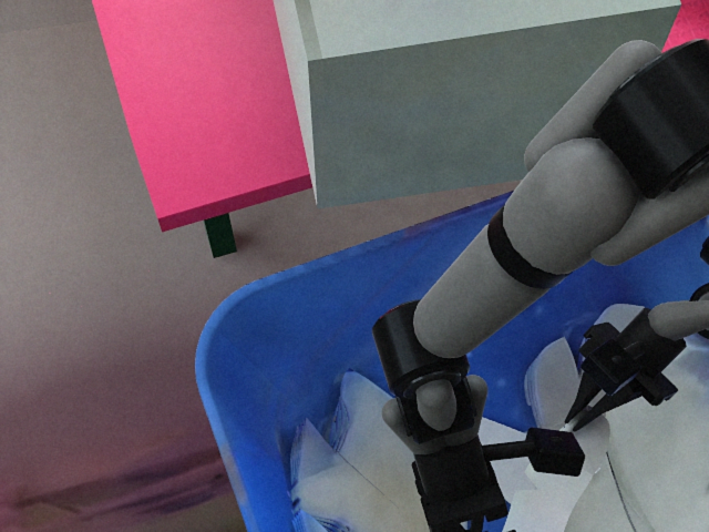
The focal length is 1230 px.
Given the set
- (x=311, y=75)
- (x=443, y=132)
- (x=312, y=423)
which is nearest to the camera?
(x=311, y=75)

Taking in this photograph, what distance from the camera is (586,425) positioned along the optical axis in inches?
51.61

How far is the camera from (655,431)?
1394 millimetres

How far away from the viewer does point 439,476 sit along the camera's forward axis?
1.018 m

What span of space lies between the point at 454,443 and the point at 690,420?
1.516 ft

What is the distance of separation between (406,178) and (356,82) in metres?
0.198

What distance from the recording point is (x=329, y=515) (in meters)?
1.356

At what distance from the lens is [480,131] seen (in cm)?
113.3

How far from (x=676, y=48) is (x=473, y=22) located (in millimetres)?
283

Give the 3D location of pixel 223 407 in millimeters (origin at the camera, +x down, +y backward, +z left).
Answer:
(148, -1296, 138)

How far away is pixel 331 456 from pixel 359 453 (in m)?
0.033

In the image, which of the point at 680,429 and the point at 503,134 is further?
the point at 680,429

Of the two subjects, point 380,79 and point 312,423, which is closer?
point 380,79

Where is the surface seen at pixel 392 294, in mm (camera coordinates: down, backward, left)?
(32, -1411, -44)

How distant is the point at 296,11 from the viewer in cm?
99.9

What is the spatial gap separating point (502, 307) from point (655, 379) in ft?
1.529

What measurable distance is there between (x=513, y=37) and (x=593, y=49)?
82 millimetres

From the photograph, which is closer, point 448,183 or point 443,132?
point 443,132

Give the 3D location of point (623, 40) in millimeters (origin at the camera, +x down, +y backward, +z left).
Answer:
(-189, -1031, -225)

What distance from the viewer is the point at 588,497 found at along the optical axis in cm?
140.2

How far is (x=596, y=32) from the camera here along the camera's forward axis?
101.3cm

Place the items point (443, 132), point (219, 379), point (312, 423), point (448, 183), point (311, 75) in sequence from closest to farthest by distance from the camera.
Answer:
point (311, 75) < point (443, 132) < point (448, 183) < point (219, 379) < point (312, 423)

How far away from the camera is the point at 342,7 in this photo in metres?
0.996
